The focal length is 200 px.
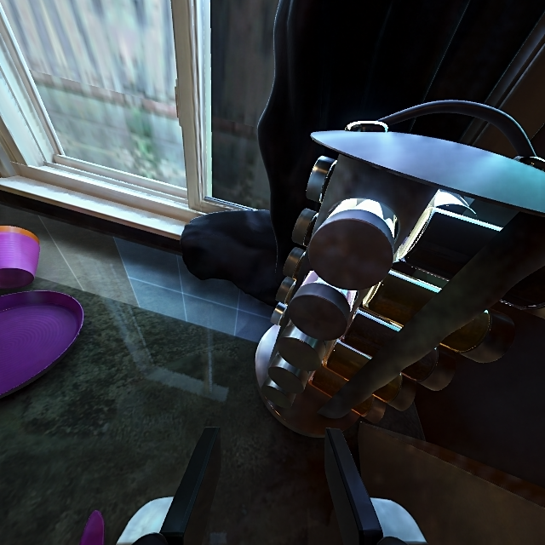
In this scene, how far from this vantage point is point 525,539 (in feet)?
0.365

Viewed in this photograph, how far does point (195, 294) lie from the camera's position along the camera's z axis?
0.437 meters

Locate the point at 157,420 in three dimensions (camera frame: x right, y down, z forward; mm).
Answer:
(-152, 196, 269)

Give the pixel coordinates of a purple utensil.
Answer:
(94, 527)

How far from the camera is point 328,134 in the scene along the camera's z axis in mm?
132

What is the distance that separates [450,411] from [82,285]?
65.9cm

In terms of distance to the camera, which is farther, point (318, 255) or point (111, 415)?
point (111, 415)

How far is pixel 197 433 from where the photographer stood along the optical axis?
0.873ft

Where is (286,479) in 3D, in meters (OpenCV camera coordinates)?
(0.017, 0.255, 0.249)

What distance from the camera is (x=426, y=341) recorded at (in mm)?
155

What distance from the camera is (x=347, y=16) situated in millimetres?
175

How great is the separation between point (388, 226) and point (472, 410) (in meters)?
0.319

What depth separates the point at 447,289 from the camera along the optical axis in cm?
12.5

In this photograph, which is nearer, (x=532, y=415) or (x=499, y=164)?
(x=499, y=164)

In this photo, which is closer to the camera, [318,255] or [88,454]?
[318,255]

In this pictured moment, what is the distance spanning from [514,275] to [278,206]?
0.848ft

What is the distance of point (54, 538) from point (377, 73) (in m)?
0.551

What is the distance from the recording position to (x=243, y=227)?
43.1cm

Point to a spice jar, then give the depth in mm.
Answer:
(493, 337), 143 mm
